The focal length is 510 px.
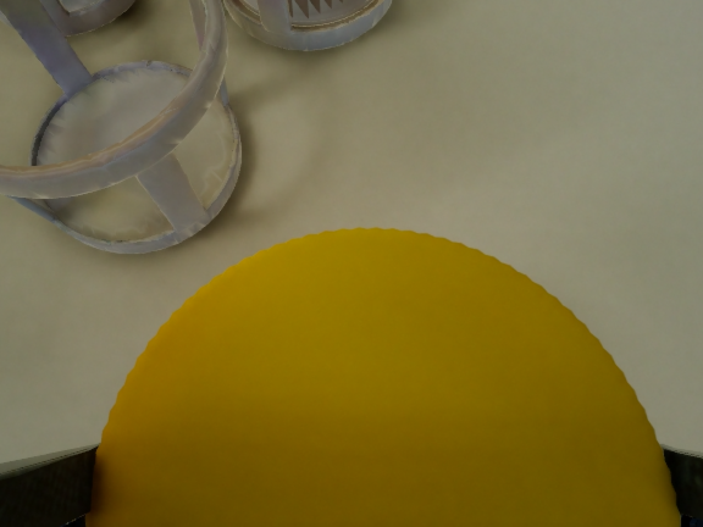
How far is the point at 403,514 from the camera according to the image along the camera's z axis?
3.00 inches

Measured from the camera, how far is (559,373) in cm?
8.6

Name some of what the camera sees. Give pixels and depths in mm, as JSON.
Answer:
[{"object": "grey holder", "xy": [104, 186], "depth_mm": 134}]

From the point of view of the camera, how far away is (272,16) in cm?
20.9

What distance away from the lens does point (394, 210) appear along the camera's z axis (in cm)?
20.6

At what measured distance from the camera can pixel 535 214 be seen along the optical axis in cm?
20.7

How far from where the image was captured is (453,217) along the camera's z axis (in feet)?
0.67

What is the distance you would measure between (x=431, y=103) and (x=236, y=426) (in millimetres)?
180

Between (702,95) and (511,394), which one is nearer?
(511,394)

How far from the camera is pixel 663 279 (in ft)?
0.66

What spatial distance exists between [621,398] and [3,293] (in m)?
0.21

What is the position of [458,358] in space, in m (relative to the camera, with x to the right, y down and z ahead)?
(0.017, 0.016, 0.085)

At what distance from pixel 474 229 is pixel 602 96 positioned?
3.35 inches

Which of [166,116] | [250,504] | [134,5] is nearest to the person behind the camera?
[250,504]

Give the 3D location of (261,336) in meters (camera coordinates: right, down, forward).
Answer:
(-0.015, 0.012, 0.084)

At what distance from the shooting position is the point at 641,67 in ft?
0.76

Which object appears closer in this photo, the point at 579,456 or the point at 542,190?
the point at 579,456

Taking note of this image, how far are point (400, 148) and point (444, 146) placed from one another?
1.8 centimetres
